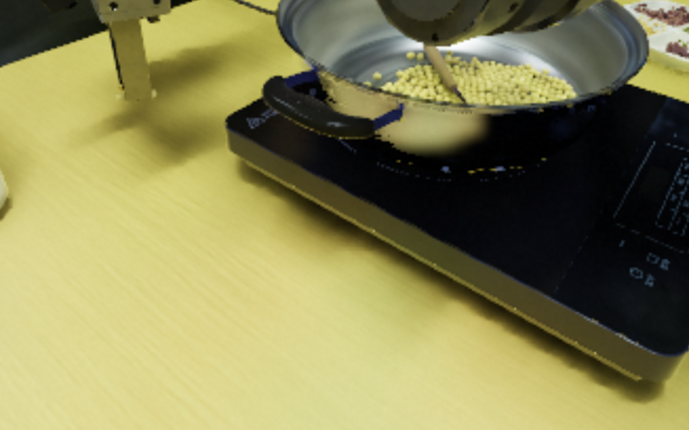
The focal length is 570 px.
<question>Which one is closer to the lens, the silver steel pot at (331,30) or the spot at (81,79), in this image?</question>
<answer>the silver steel pot at (331,30)</answer>
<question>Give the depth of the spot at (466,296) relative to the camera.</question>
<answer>It's roughly 39.6 centimeters from the lens.</answer>
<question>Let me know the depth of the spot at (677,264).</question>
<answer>Roughly 33.9 centimeters.</answer>
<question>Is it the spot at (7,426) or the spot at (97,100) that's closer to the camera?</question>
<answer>Looks like the spot at (7,426).</answer>
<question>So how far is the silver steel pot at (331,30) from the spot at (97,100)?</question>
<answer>Straight line: 25.4 centimeters.</answer>
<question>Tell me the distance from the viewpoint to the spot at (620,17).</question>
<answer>About 42.2 centimeters.</answer>
